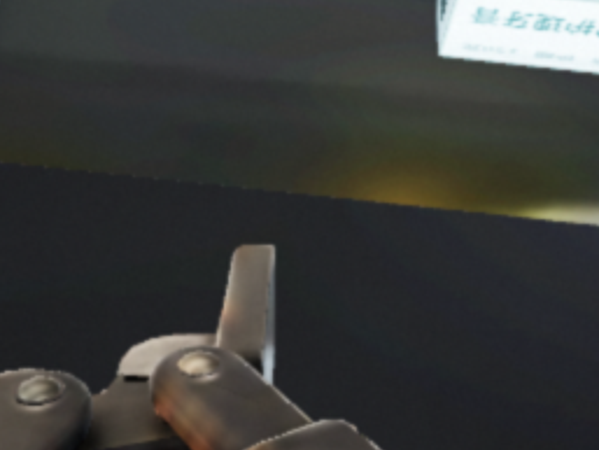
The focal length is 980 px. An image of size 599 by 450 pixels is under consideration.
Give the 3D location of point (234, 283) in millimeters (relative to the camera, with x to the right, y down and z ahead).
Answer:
(-10, 9, 143)

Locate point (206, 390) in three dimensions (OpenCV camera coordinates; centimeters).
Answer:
(-1.1, 1.9, 11.0)

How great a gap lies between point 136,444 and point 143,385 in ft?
0.04

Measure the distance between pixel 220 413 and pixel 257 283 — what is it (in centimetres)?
3.9

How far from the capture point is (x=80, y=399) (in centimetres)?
11.0

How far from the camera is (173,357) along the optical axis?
117 millimetres

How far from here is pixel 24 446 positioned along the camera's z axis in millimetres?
101

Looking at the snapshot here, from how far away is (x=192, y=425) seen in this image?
4.17 inches

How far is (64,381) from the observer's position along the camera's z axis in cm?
11.3

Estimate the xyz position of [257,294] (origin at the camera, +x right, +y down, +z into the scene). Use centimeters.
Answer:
(-0.6, 1.0, 13.9)

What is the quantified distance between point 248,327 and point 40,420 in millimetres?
33

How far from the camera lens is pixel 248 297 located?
139 mm

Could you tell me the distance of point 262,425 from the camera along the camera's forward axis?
104mm

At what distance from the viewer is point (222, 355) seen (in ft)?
0.39

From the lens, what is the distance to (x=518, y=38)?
400 millimetres
